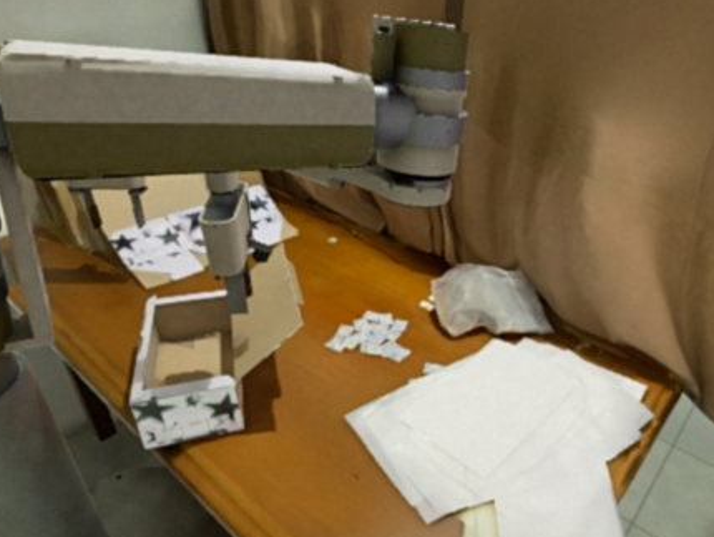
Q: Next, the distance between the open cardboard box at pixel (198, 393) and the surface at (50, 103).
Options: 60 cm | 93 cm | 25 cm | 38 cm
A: 60 cm
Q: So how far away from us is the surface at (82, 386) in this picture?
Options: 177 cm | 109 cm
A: 177 cm
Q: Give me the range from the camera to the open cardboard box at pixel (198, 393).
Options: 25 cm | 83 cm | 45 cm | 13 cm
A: 83 cm
